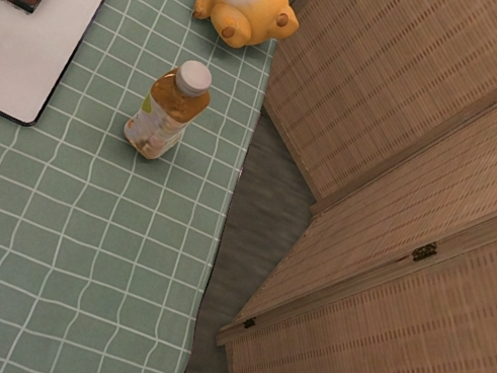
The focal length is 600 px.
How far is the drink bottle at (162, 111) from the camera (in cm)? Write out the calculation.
True span ≈ 5.8 cm
Opposite edges: (145, 97), (183, 130)
Span in the image = sqrt((183 - 145)^2 + (130 - 97)^2) = 50 px
Distance = focal length * true span / span in the image = 600 * 5.8 / 50 = 69.6 cm
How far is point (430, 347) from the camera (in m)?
0.93
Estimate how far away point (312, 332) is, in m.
1.20
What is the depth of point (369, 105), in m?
1.54
